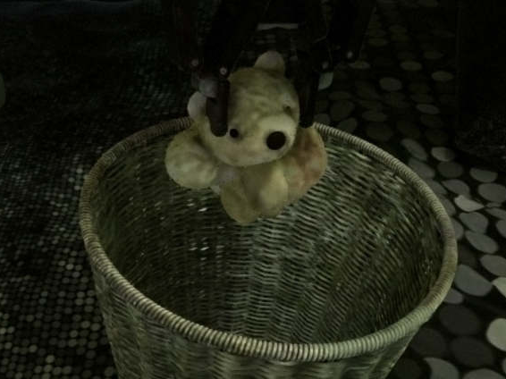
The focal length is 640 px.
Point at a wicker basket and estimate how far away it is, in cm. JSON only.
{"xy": [147, 330], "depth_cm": 40.2}
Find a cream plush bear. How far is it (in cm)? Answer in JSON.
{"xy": [257, 130], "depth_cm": 39.6}
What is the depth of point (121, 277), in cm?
40.1
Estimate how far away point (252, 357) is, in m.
0.375
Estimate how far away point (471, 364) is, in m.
0.673
